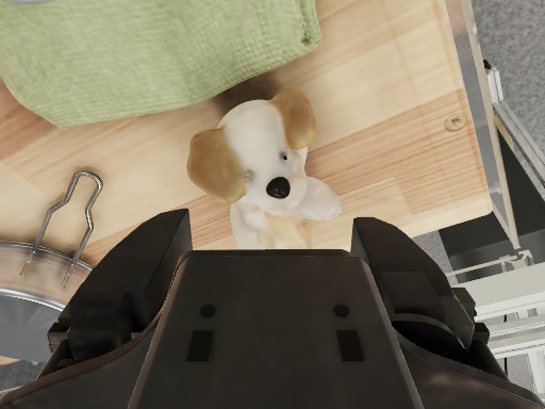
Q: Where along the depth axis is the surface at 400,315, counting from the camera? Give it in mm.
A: 75 mm
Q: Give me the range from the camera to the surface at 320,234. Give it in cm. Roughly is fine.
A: 21 cm
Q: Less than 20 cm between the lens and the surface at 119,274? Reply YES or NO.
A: YES
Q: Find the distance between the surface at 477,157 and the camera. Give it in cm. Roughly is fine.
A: 17 cm
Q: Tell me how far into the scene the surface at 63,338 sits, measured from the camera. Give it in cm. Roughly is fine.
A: 9 cm
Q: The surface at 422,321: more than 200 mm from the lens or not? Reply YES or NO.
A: NO
